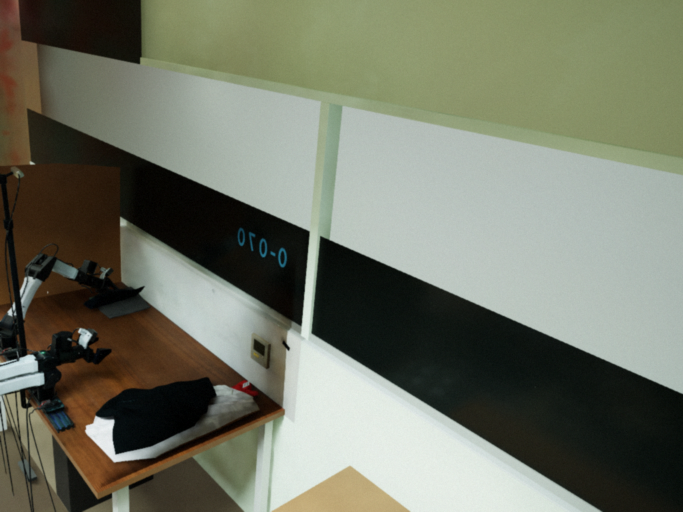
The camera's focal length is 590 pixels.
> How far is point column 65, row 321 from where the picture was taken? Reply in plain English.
About 305cm.
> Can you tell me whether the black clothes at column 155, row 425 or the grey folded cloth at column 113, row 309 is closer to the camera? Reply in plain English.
The black clothes, by the look of it.
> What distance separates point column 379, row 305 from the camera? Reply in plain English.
I'd say 205cm.
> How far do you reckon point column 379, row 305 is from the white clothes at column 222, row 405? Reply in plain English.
My estimate is 86cm.
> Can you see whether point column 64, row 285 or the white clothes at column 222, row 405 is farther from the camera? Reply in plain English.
That would be point column 64, row 285.
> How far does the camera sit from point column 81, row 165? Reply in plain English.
I'd say 318cm.
